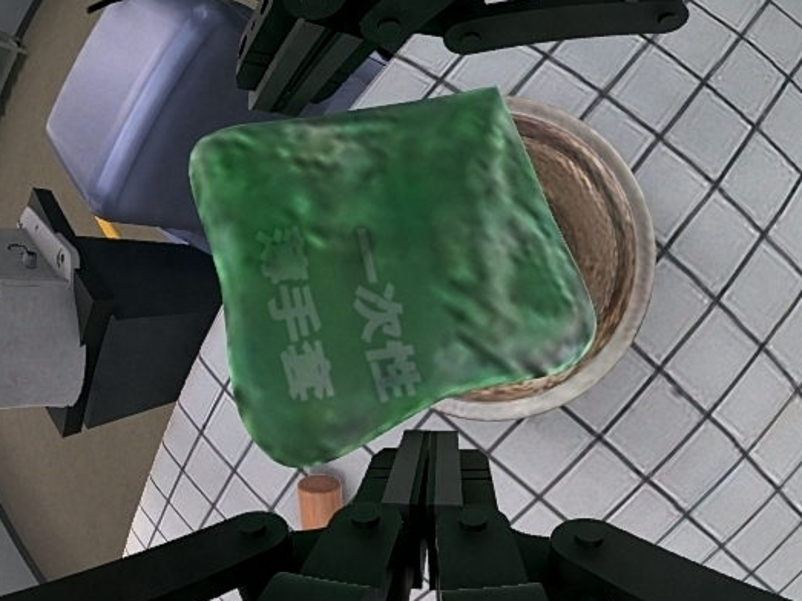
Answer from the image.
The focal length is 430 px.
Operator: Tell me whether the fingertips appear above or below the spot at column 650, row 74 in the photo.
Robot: Below
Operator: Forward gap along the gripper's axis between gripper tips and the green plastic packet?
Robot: 7 mm
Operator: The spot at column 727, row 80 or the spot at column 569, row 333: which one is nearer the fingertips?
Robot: The spot at column 569, row 333
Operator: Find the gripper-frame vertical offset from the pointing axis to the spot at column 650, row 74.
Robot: Up: 156 mm
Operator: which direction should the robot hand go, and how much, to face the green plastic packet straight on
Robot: Left: 3 mm, up: 52 mm
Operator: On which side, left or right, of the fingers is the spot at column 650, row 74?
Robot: Right
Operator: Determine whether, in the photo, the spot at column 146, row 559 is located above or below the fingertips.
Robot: Below
